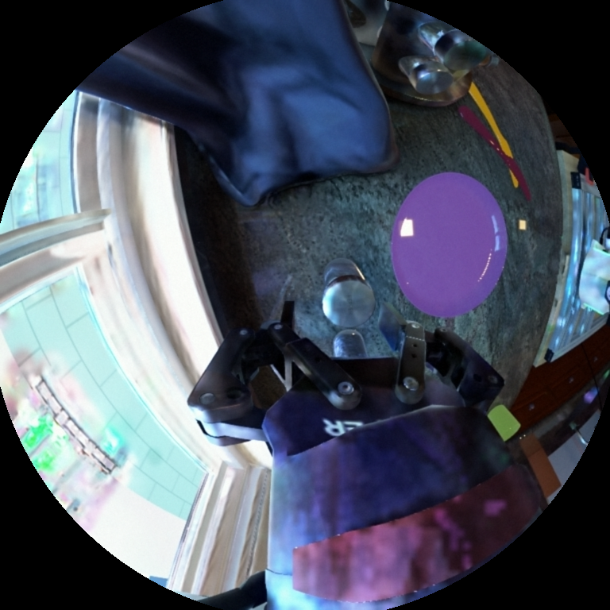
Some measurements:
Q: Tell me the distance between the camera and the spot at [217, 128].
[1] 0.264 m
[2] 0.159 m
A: 2
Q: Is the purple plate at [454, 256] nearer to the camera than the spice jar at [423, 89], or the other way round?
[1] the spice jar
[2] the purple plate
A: 1
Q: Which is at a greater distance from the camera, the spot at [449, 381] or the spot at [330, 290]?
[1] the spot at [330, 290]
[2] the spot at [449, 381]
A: 1
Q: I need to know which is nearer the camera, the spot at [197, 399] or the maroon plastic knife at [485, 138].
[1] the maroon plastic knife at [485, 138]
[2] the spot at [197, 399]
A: 2
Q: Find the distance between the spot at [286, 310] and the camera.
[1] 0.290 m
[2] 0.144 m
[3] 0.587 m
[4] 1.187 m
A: 2
